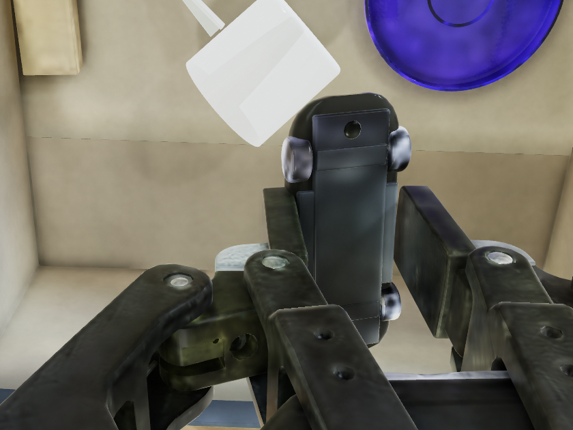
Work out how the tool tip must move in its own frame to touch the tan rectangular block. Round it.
left 0.11 m; up 0.02 m; forward 0.14 m
